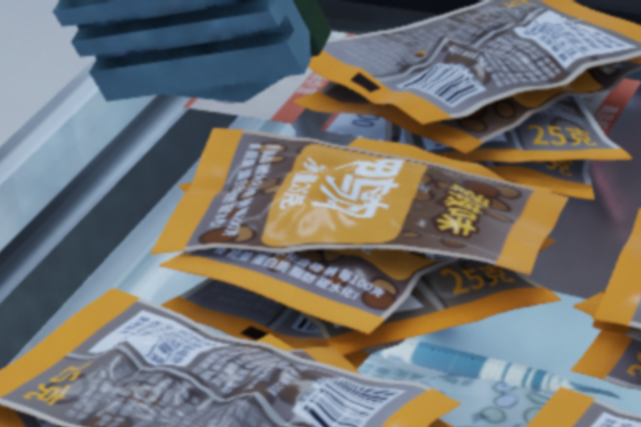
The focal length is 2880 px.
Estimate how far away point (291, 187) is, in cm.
88.6
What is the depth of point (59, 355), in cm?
80.6
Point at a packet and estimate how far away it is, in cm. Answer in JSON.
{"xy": [234, 184], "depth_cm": 90.8}
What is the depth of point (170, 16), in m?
0.29
